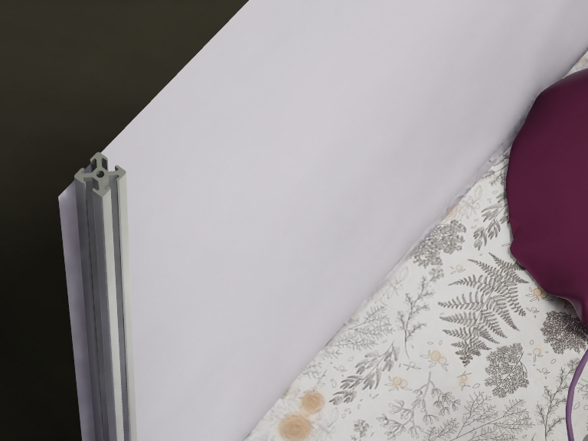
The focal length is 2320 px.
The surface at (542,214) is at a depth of 2.9 metres.
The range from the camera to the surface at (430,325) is 2.8 metres.
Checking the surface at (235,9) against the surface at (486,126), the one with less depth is the surface at (486,126).
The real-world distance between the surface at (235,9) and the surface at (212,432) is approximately 1.5 metres.
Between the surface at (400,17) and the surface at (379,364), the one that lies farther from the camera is the surface at (379,364).
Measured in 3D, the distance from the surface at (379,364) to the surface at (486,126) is 0.3 metres.
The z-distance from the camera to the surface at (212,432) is 2.6 metres.
